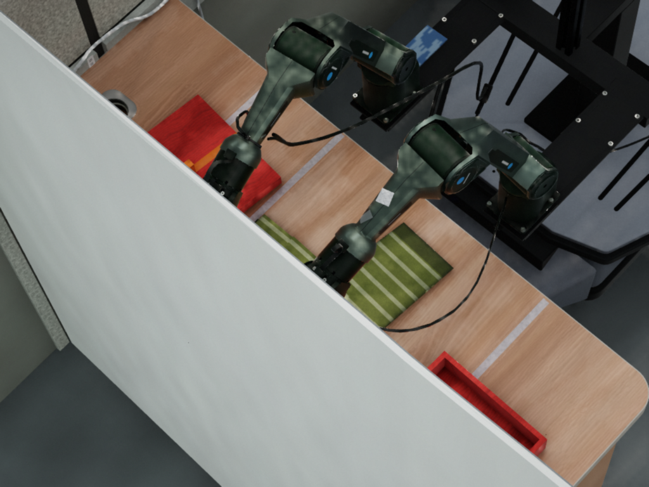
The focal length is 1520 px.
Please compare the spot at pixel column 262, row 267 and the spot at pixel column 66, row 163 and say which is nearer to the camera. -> Closer: the spot at pixel column 262, row 267
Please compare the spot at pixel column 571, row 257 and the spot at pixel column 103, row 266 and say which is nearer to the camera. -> Closer: the spot at pixel column 103, row 266
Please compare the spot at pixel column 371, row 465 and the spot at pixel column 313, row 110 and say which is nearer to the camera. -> Closer: the spot at pixel column 371, row 465
